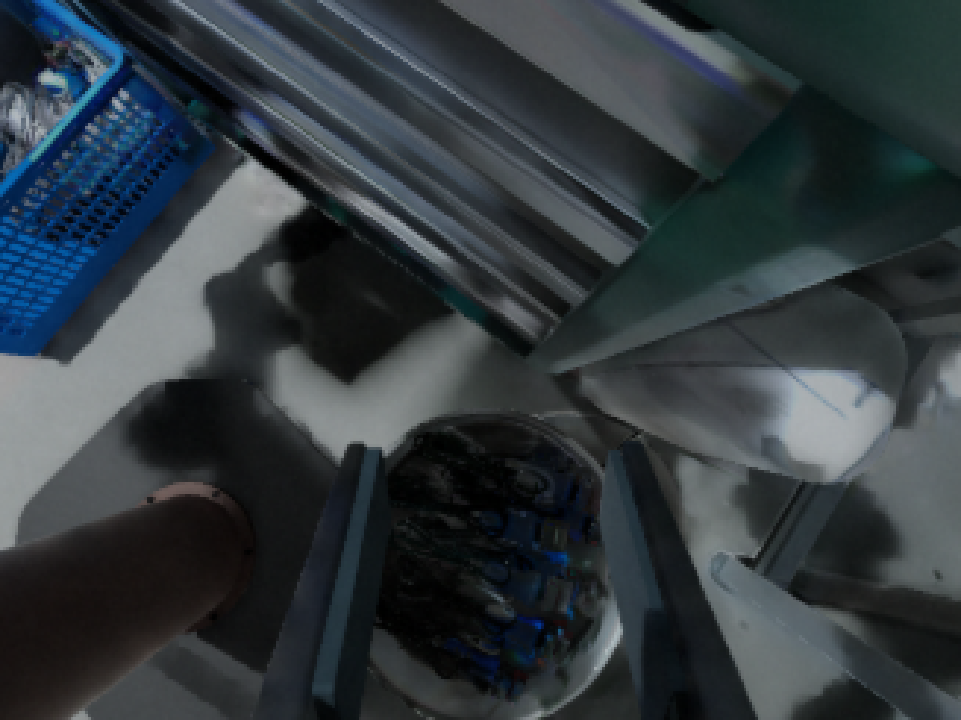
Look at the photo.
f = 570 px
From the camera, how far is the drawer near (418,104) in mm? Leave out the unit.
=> 238
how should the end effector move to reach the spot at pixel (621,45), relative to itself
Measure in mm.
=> right by 26; up by 77; forward by 44
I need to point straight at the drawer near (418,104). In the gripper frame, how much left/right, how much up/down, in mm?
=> left by 28; up by 39
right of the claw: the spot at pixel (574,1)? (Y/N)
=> Y.
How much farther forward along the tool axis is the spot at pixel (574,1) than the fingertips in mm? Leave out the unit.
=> 47
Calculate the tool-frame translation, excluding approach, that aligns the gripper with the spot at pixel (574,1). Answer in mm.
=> right by 16; up by 85
